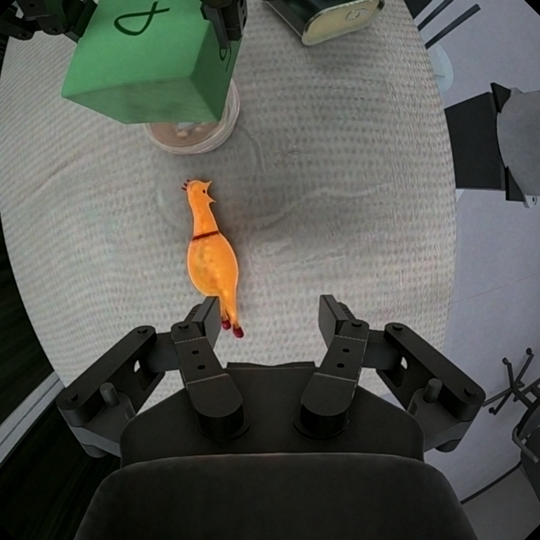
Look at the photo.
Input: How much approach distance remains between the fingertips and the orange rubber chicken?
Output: 6 centimeters from the fingertips.
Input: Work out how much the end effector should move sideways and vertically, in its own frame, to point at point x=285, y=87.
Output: The alignment correction needed for point x=285, y=87 in gripper coordinates is 2 centimeters right and 18 centimeters up.
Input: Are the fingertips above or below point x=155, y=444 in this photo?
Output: The fingertips appear above point x=155, y=444 in the photo.
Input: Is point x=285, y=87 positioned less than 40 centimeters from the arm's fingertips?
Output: yes
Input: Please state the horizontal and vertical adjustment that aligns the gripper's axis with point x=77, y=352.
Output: The move is 27 centimeters left and 12 centimeters down.
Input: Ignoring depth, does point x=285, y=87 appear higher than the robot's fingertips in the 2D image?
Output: Yes.
